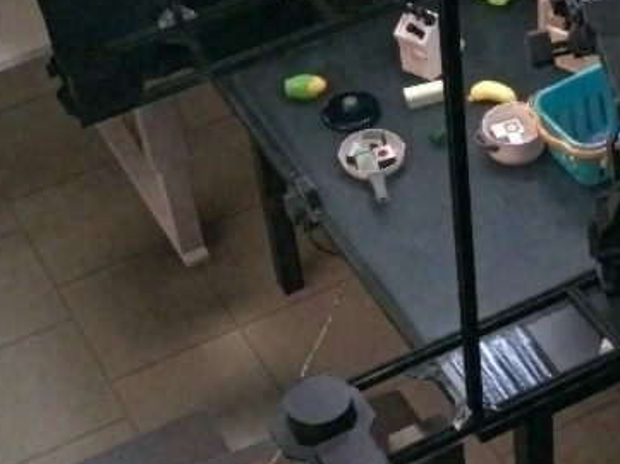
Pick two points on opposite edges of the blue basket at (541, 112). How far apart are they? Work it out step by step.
Actual size: about 18.8 cm
Edge pixels: (561, 82), (605, 178)
Size in pixels = sqrt((605 - 561)^2 + (178 - 82)^2) = 106 px
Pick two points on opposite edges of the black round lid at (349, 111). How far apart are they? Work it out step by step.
Actual size: about 11.4 cm
Edge pixels: (321, 111), (382, 111)
Size in pixels = 382 - 321 = 61 px
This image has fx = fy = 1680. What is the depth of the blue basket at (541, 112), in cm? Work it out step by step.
Depth = focal length * actual size / size in pixels = 1680 * 18.8 / 106 = 298.0 cm
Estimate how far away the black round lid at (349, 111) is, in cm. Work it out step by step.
Depth = focal length * actual size / size in pixels = 1680 * 11.4 / 61 = 314.0 cm
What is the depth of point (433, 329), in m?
2.739
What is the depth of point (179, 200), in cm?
382.9
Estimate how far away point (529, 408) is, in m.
2.618
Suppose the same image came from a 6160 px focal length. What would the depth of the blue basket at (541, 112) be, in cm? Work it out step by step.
Depth = focal length * actual size / size in pixels = 6160 * 18.8 / 106 = 1092.5 cm
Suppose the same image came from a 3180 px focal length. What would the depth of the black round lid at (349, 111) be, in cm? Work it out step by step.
Depth = focal length * actual size / size in pixels = 3180 * 11.4 / 61 = 594.3 cm
